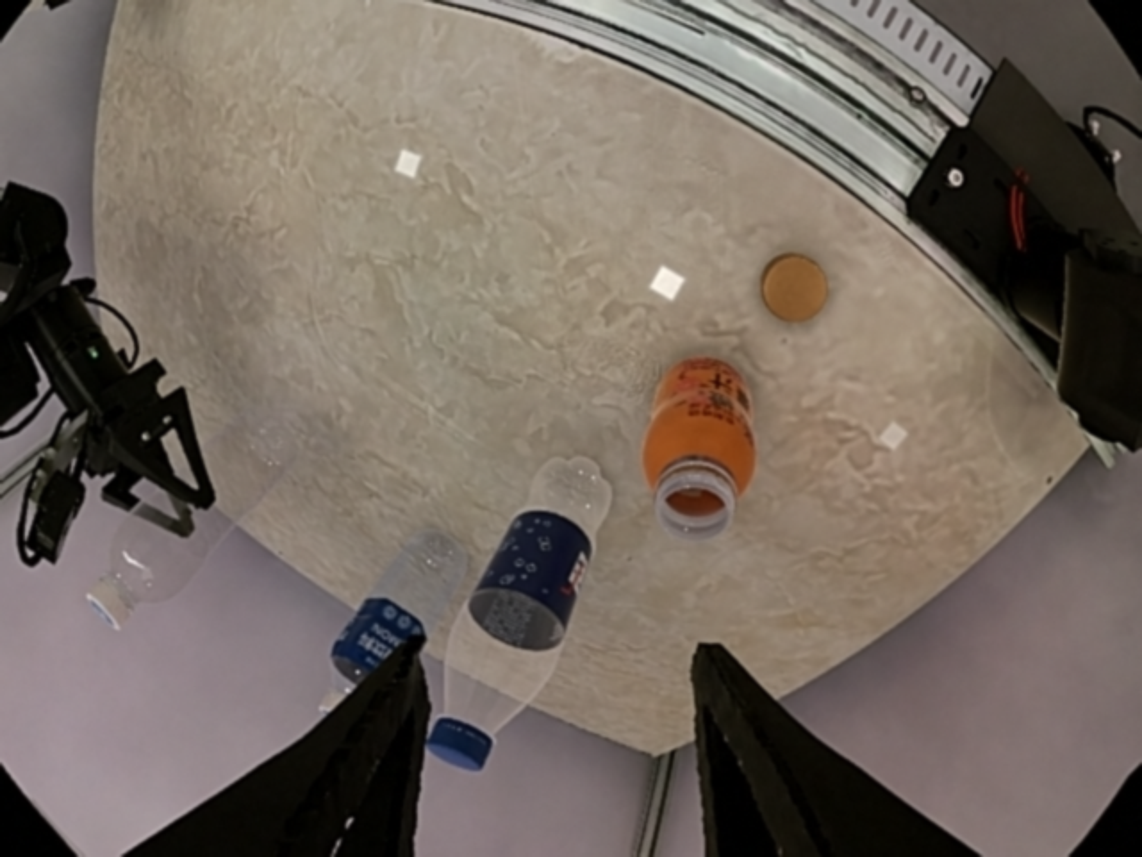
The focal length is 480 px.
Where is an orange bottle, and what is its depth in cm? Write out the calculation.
Position in the image: (693, 402)
Edge pixels: (642, 449), (756, 449)
Size in the image = 756 − 642 = 114 px
Actual size ≈ 5.8 cm
Distance = focal length × actual size / size in the image = 480 × 5.8 / 114 = 24.4 cm
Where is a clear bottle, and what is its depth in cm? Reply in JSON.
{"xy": [143, 543], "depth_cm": 20.1}
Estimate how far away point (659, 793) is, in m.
0.58
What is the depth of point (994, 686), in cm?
25.5
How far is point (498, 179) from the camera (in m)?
0.27
